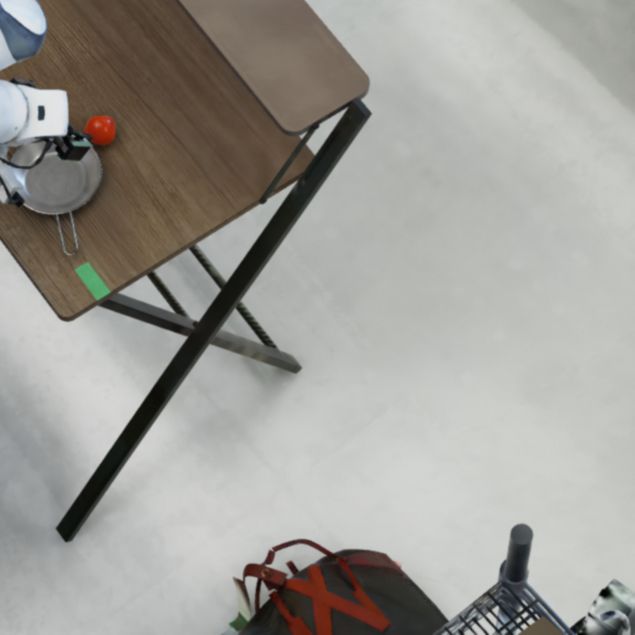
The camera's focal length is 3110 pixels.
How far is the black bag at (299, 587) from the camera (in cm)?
486.0
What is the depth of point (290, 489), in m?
5.068
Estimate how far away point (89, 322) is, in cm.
521.4
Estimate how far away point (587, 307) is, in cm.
521.1
